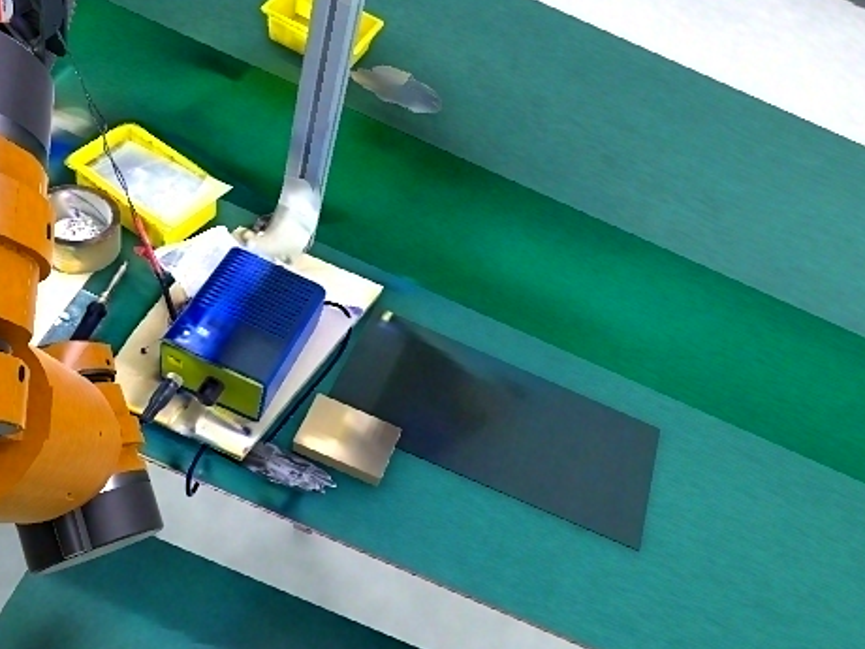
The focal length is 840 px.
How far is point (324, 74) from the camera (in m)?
0.849
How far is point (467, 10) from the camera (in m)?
1.527
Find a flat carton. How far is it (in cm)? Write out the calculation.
Position in the image: (324, 435)
Opposite edges: (302, 420), (389, 457)
Size in pixels = √((389 - 302)² + (457 - 420)²) = 95 px
Actual size ≈ 10.3 cm
Depth = focal length · actual size / size in pixels = 840 · 10.3 / 95 = 91.1 cm
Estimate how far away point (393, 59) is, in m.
1.379
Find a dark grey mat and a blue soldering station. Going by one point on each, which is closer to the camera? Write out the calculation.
Dark grey mat: at (469, 431), depth ≈ 98.8 cm
Blue soldering station: at (220, 324), depth ≈ 86.7 cm
Comparison: 86.7 < 98.8
Closer: blue soldering station
